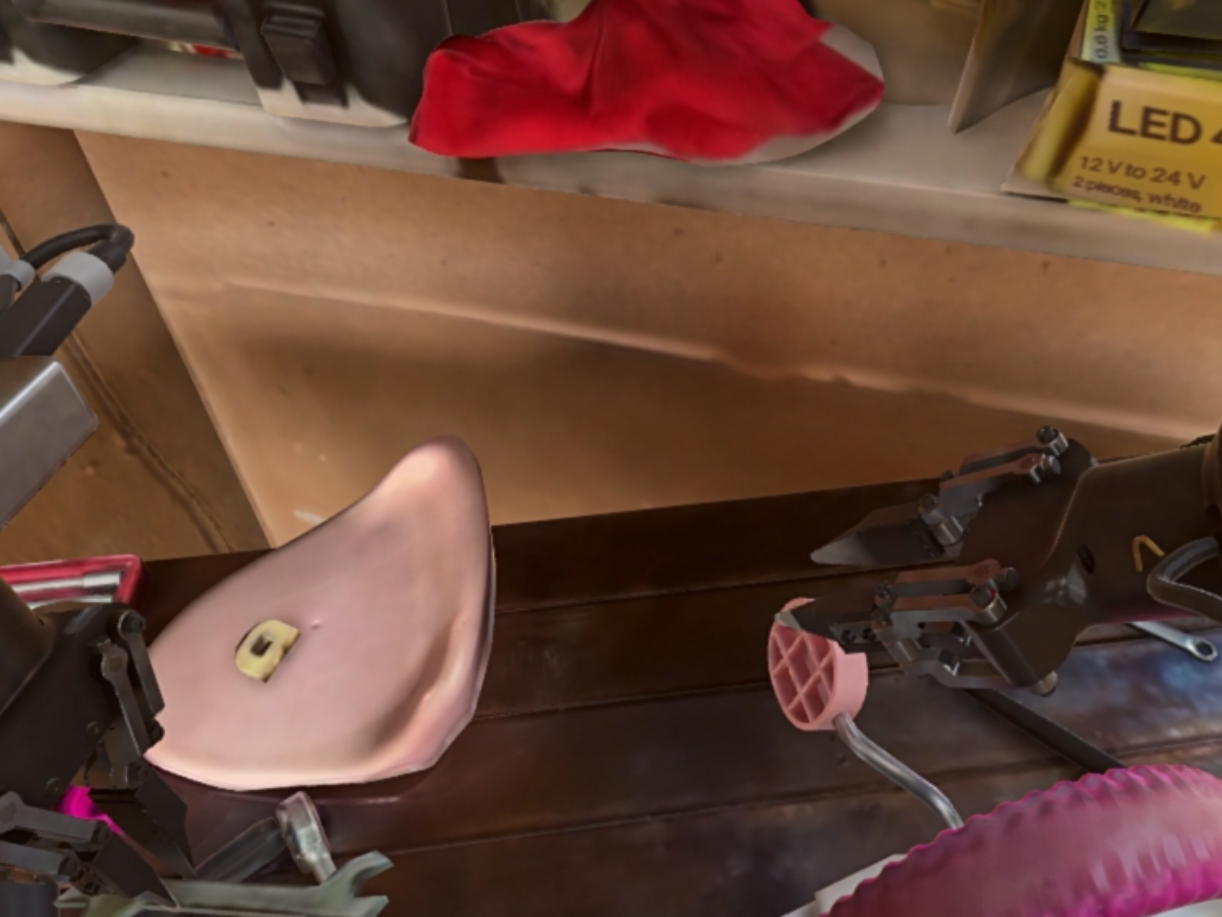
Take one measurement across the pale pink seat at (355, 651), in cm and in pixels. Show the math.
Actual span ≈ 22.3 cm
Opposite edges: (180, 774), (494, 555)
Span in pixels = sqrt((494 - 180)^2 + (774 - 555)^2) = 383 px
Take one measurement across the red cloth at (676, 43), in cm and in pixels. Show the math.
Actual span ≈ 22.3 cm
Opposite edges: (450, 35), (874, 51)
Span in pixels = sqrt((874 - 450)^2 + (51 - 35)^2) = 424 px
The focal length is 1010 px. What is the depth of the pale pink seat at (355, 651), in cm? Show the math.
Depth = focal length * actual span / span in pixels = 1010 * 22.3 / 383 = 58.8 cm
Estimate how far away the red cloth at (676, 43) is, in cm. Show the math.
Depth = focal length * actual span / span in pixels = 1010 * 22.3 / 424 = 53.1 cm
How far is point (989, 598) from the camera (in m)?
0.300
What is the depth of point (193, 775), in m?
0.579
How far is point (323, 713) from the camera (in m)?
0.585
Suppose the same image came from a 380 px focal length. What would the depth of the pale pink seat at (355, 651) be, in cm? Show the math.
Depth = focal length * actual span / span in pixels = 380 * 22.3 / 383 = 22.1 cm
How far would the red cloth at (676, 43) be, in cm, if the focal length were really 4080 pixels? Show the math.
Depth = focal length * actual span / span in pixels = 4080 * 22.3 / 424 = 214.6 cm
